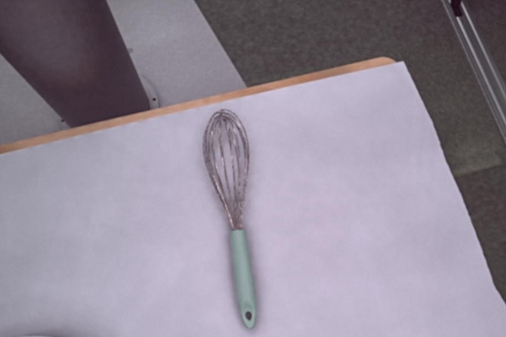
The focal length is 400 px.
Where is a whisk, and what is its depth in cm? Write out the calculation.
Pixel: (244, 296)
Endpoints: (222, 109), (241, 316)
Size in the image = sqrt((241 - 222)^2 + (316 - 109)^2) = 208 px
Real size: about 27.5 cm
Depth = focal length * real size / size in the image = 400 * 27.5 / 208 = 52.9 cm
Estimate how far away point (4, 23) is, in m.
0.43
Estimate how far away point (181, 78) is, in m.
0.82
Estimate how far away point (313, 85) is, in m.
0.60
